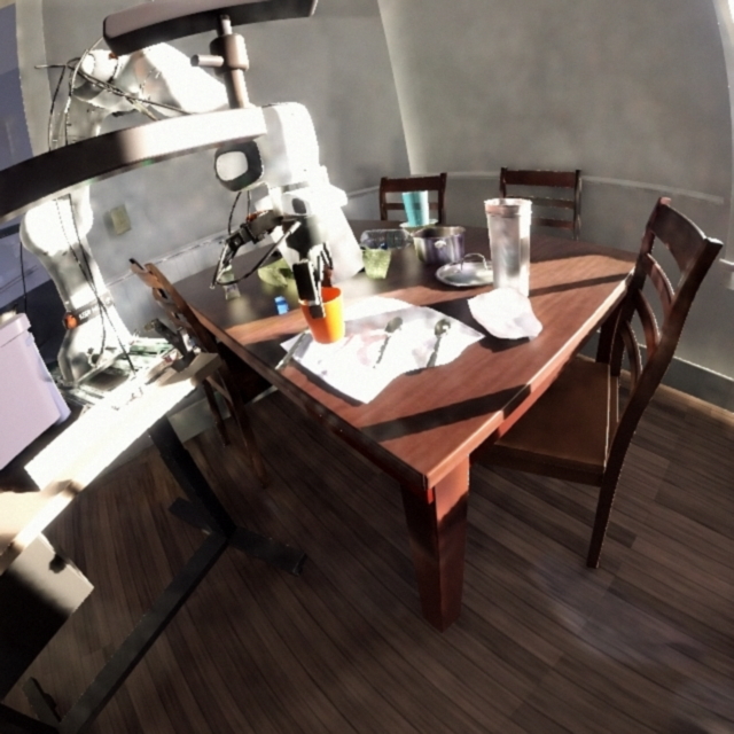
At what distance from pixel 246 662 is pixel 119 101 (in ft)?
4.62

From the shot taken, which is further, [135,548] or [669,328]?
[135,548]

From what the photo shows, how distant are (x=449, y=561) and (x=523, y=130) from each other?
1.80m

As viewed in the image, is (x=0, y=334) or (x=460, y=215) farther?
(x=460, y=215)

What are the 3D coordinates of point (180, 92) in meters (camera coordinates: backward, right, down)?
(-0.454, -0.316, -0.465)

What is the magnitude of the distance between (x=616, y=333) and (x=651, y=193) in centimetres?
84.5

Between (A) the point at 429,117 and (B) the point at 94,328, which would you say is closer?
(B) the point at 94,328

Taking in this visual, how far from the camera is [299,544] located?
1.15 m

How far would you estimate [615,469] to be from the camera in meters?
0.65

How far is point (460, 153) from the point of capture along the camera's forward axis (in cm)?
176.9

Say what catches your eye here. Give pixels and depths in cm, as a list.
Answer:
- large white cloth (367, 320): 73.9 cm
- chair (565, 412): 82.3 cm
- small white napkin (493, 311): 66.7 cm
- metal pot lid (481, 278): 82.3 cm
- tall tumbler (515, 257): 65.4 cm
- orange cup (335, 317): 62.1 cm

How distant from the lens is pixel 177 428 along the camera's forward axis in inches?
66.37

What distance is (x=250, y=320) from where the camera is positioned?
2.847ft

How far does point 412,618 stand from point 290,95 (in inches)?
86.72

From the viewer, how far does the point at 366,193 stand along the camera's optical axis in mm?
1960

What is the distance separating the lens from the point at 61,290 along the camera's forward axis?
60.5 cm

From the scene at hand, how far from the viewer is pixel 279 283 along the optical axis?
1.02m

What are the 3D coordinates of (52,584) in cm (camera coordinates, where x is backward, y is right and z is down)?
(-42.4, -57.8, 39.9)
